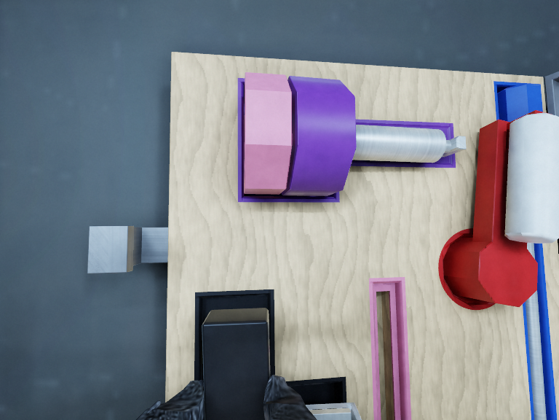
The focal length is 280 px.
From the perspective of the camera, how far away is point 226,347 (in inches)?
3.33

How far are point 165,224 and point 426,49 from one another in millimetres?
168

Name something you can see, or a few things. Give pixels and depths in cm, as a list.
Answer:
- pink faceted knob [276,98]: 9.0 cm
- long rod [535,356]: 12.7 cm

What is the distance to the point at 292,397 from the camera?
7.9 cm

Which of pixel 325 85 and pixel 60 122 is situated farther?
pixel 60 122

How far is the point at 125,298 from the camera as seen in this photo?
0.420 feet

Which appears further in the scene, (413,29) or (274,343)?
(413,29)

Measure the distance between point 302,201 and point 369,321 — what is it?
0.188 ft

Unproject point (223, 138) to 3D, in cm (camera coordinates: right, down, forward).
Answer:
(-2.3, -2.9, 11.7)

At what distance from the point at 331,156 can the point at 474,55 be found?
13.5cm

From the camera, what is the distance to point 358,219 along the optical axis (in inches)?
4.78

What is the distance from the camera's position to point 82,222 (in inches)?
5.04

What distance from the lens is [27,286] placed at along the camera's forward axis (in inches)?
4.85

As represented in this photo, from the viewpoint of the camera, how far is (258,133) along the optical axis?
0.089 metres

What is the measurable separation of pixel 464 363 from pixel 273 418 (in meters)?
0.098

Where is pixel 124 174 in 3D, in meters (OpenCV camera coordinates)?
(-0.072, -0.016, 0.132)

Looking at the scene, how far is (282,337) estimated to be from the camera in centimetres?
11.4

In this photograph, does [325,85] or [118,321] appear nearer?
[325,85]
